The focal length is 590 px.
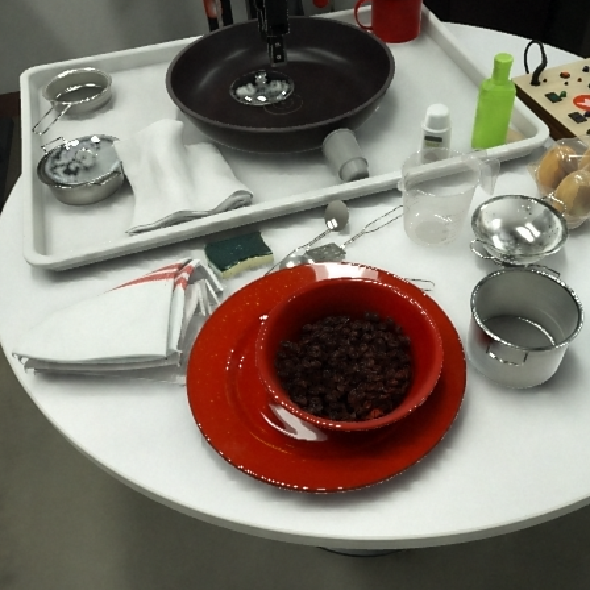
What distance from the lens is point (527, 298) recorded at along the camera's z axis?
0.561 m

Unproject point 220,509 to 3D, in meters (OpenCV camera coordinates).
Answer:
(-0.061, 0.177, 0.478)

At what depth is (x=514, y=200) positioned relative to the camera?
0.649 metres

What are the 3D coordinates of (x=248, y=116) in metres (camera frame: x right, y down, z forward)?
(-0.064, -0.249, 0.852)

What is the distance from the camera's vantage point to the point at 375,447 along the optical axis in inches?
19.15

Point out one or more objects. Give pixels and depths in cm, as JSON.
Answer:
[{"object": "red bowl", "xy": [285, 320], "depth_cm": 54.8}, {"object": "small steel pan", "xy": [90, 92], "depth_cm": 93.3}, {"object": "green bottle", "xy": [493, 106], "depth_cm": 71.6}, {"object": "clear measuring jug", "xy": [428, 215], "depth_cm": 61.3}]

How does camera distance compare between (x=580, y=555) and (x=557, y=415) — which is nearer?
(x=557, y=415)

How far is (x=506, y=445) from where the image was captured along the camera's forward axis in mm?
491

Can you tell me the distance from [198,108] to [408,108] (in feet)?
0.983

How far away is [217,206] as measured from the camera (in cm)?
69.3

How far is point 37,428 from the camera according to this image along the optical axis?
1408 millimetres

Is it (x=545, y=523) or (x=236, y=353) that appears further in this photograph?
(x=545, y=523)

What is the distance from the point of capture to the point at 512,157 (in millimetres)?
749

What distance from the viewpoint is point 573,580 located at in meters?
1.061

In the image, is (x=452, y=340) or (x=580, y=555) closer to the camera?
(x=452, y=340)

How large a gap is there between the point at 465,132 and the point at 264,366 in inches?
18.98

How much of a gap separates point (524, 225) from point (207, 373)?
0.386 metres

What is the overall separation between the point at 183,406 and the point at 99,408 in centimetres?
7.9
